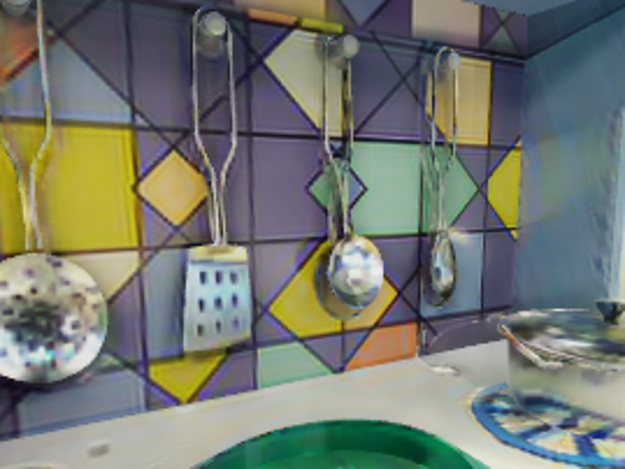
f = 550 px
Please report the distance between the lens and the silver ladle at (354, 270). 11.5 inches
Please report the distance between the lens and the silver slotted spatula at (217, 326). 9.8 inches
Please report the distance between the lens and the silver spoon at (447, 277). 12.2 inches
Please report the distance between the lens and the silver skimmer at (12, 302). 8.7 inches
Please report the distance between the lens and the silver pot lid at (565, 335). 9.0 inches
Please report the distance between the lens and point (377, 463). 6.4 inches
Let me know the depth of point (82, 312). 9.1 inches
